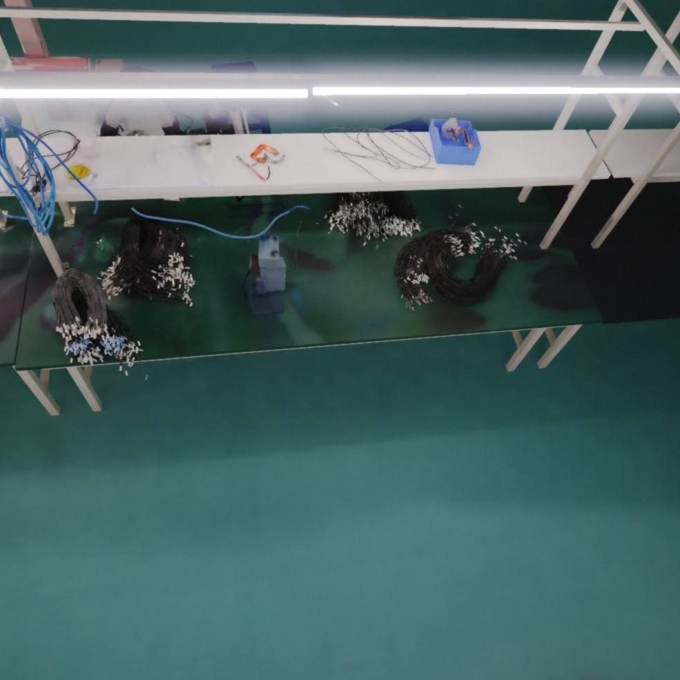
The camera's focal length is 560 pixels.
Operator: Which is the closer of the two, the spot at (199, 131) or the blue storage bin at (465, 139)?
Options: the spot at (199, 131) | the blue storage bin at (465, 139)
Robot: the blue storage bin at (465, 139)
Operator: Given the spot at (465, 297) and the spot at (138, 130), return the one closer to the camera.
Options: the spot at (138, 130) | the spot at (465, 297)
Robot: the spot at (465, 297)
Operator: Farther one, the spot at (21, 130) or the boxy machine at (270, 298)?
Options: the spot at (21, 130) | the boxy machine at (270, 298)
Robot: the boxy machine at (270, 298)
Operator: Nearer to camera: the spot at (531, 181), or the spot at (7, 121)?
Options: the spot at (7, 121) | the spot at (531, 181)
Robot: the spot at (7, 121)
